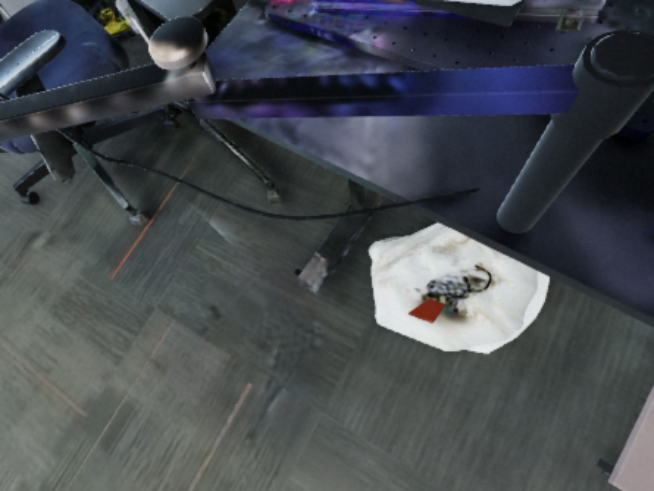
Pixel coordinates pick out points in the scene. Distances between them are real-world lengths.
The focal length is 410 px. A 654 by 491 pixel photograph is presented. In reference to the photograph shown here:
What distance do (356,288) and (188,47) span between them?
3.305 ft

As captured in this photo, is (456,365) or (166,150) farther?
(166,150)

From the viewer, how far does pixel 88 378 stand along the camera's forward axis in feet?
3.859

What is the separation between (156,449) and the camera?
3.555 feet

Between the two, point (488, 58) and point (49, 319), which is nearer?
point (488, 58)

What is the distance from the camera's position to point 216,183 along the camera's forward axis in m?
1.389

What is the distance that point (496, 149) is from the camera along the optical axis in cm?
43.5

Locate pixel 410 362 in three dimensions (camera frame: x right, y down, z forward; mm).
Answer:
(209, 304, 1107)

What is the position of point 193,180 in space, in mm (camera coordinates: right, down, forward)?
(-482, -234, 1406)

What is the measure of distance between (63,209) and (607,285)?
162.4cm

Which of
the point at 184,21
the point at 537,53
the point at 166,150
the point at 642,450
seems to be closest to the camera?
the point at 184,21

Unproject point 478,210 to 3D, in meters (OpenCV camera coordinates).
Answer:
(0.140, -0.033, 0.413)

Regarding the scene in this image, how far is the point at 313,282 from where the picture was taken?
1.143 m

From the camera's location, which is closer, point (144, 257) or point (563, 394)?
point (563, 394)

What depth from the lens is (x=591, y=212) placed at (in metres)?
0.400

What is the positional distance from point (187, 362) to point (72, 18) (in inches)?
42.35

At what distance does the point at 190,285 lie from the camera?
1255 mm

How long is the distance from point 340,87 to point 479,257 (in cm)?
93.8

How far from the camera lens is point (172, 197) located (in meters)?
1.388

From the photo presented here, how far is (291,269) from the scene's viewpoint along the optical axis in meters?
1.239

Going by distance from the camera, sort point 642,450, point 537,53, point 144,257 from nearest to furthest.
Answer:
point 537,53 < point 642,450 < point 144,257

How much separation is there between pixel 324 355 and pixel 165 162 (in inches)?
35.61

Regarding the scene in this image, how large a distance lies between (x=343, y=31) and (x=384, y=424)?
2.975ft
